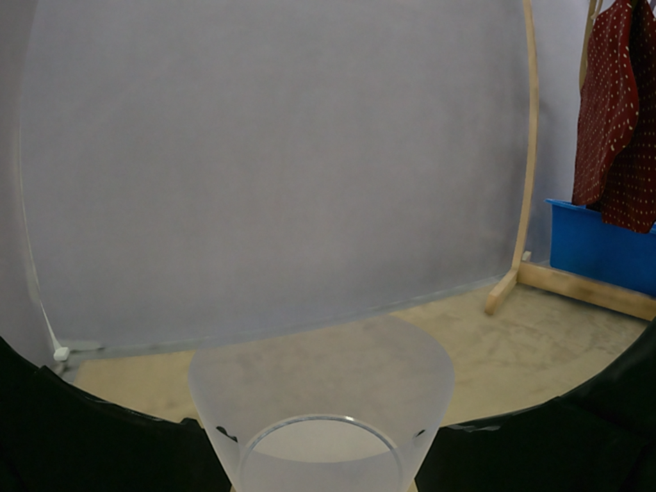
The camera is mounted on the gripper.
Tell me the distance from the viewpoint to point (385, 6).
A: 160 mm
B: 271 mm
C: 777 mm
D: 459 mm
B: 271 mm
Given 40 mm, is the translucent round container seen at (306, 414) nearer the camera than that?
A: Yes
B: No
B: No
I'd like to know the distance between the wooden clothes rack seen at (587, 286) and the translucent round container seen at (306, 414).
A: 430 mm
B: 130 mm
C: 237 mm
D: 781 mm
A: 430 mm
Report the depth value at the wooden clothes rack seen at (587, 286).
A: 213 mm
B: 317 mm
B: 317 mm
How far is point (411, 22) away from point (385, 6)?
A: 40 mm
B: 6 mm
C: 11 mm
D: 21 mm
A: 40 mm
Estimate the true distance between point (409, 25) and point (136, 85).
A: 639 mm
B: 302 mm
B: 302 mm
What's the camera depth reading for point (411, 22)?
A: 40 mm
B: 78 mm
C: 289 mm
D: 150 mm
C: 289 mm
